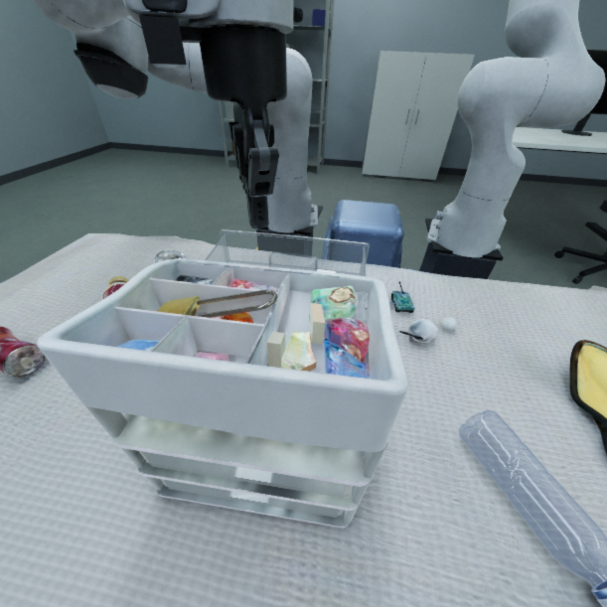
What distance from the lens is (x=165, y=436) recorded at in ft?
0.789

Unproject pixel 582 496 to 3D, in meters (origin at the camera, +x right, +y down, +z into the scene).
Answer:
(0.322, 0.222, 0.329)

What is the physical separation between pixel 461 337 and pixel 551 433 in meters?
0.183

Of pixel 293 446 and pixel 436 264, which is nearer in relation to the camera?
pixel 293 446

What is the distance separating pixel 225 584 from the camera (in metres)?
0.266

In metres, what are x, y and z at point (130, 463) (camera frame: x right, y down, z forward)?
(-0.207, 0.192, 0.345)

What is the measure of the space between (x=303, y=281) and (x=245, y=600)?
29.7 centimetres

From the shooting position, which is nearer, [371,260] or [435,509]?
[435,509]

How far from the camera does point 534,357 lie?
0.489 meters

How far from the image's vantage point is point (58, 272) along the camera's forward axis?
64.2 cm

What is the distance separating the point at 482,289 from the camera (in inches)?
25.07

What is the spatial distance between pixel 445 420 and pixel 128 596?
393mm

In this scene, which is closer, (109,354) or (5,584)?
(109,354)

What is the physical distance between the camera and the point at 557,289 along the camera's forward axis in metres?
0.642

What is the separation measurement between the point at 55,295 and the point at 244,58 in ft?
1.946

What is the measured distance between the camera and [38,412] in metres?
0.389

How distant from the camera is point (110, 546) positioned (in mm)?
285

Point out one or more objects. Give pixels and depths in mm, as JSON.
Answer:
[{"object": "clear plastic bottle", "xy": [575, 526], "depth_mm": 263}]
